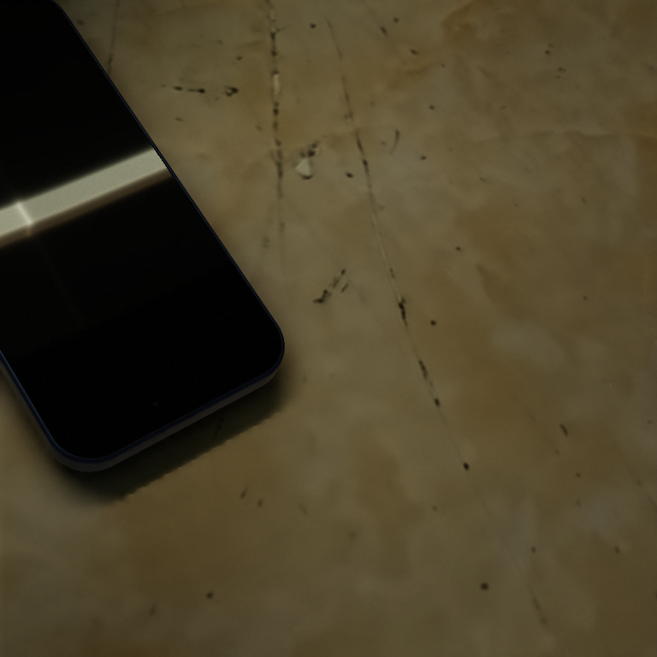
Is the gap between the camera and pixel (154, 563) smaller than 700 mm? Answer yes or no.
yes
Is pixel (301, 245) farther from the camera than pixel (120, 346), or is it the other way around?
Pixel (301, 245) is the farther one.
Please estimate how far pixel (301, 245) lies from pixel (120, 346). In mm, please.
Somewhere around 72 mm.
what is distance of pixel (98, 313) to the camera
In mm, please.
The depth is 284 mm.
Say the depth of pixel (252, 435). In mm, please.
294 mm.
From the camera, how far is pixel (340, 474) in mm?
Its depth is about 297 mm.
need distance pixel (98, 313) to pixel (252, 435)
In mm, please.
It's about 54 mm.
